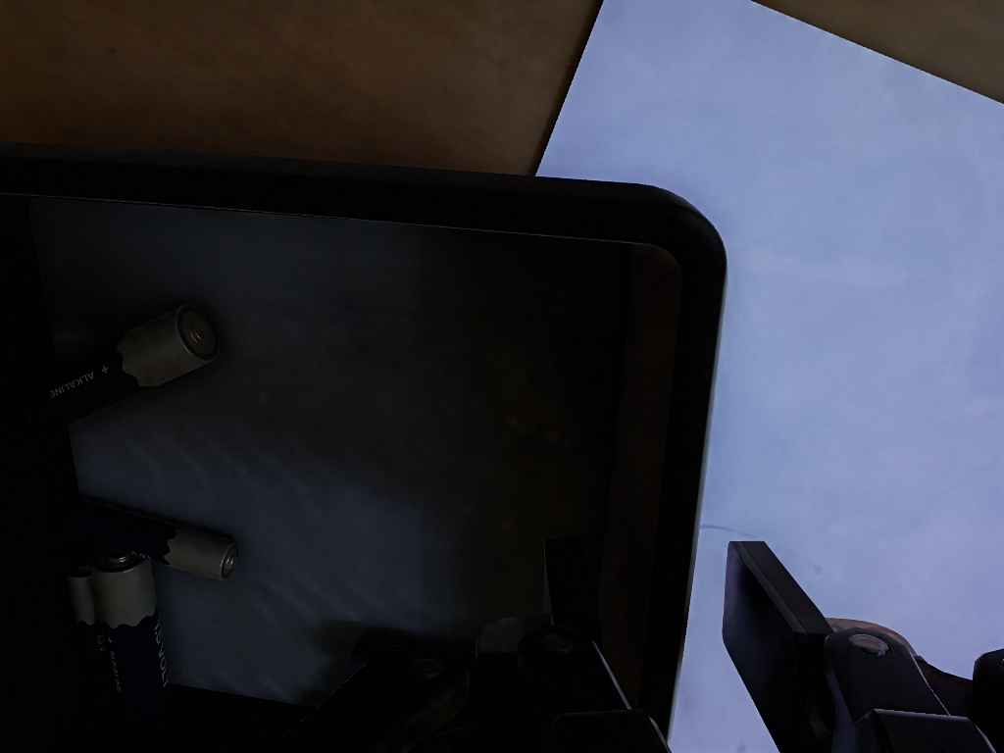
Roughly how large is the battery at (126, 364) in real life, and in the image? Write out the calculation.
Real span ≈ 5.1 cm
Edge pixels: (22, 412), (214, 325)
Apparent span = √((214 − 22)² + (412 − 325)²) = 211 px
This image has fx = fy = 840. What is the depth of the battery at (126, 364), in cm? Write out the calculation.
Distance from the camera = focal length × real span ÷ apparent span = 840 × 5.1 ÷ 211 = 20.3 cm
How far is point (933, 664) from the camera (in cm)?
20.1
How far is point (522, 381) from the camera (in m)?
0.19
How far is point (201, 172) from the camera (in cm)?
13.3
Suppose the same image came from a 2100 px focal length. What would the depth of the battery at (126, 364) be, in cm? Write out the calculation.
Distance from the camera = focal length × real span ÷ apparent span = 2100 × 5.1 ÷ 211 = 50.8 cm
